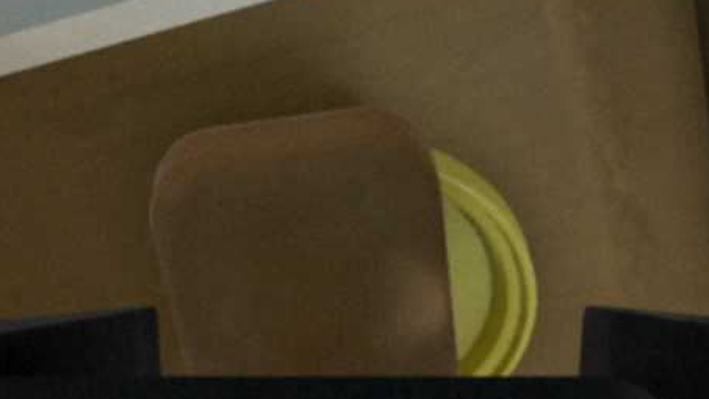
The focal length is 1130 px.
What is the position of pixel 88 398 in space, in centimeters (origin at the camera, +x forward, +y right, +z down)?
(7.3, -1.7, 1.3)

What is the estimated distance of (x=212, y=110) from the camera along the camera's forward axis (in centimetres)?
18.2

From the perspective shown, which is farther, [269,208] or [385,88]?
[385,88]

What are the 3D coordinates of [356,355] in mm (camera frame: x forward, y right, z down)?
(170, 0, 24)

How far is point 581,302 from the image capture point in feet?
0.67

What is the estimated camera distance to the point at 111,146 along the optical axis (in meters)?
0.18

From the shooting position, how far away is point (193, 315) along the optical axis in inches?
6.54

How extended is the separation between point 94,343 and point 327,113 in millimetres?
58

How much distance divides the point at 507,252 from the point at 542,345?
29 millimetres

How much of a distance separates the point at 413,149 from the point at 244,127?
25 millimetres

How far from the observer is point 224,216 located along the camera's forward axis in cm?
15.7

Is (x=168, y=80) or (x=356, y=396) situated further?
(x=168, y=80)

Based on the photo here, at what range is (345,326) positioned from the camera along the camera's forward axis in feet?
0.55

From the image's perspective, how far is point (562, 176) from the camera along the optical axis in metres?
0.19

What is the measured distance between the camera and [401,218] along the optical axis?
0.523 ft

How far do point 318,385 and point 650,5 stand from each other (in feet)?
0.39

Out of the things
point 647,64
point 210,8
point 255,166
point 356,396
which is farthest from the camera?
point 647,64

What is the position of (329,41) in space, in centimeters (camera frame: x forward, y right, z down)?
(17.7, -0.4, -2.5)

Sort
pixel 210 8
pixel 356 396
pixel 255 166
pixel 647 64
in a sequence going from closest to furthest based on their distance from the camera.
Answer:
pixel 356 396, pixel 210 8, pixel 255 166, pixel 647 64

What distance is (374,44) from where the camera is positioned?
0.582 ft

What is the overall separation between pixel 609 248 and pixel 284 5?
0.235 ft

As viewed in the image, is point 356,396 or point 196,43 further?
point 196,43

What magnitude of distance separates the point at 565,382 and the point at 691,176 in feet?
0.40
